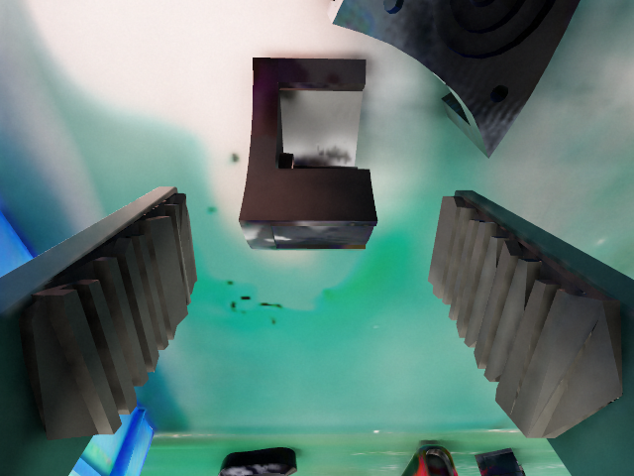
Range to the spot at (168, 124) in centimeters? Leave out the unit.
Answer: 14
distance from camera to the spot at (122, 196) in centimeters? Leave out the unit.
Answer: 16
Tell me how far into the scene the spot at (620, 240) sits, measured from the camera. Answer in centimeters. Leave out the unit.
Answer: 18
